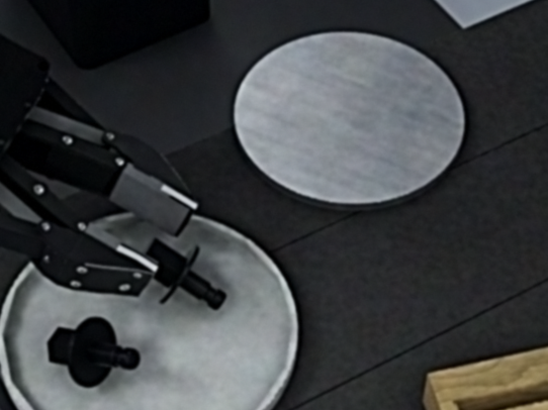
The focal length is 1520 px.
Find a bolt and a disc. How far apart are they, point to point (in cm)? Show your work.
Bolt: at (168, 259), depth ≈ 72.1 cm
Disc: at (313, 145), depth ≈ 80.1 cm
Offset across the image ≈ 8.9 cm
Depth offset = 80.1 − 72.1 = 8.0 cm
Total distance = √(offset across the image² + depth offset²) = √(8.9² + 8.0²) = 12.0 cm
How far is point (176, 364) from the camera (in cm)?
71.6
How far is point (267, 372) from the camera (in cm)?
71.5
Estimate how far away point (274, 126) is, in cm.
80.9
